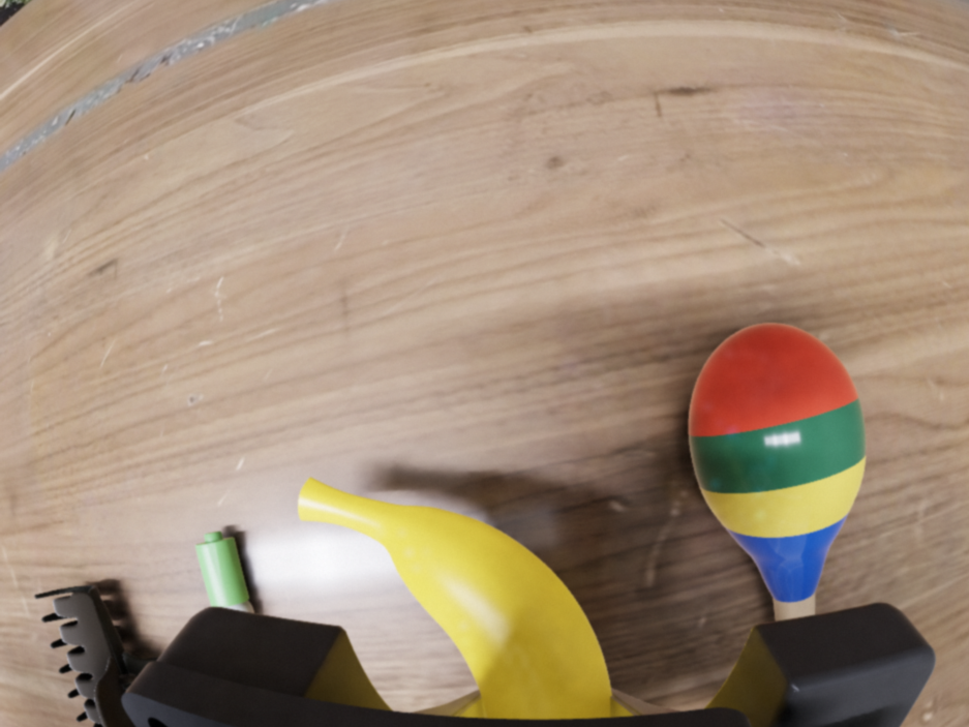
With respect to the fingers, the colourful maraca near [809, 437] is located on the right.
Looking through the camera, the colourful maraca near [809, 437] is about 4.7 in away.
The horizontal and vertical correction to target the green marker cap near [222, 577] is 4.6 in left and 0.8 in up.
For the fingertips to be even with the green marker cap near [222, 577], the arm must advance 0.9 in.
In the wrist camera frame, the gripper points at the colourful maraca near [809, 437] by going up.
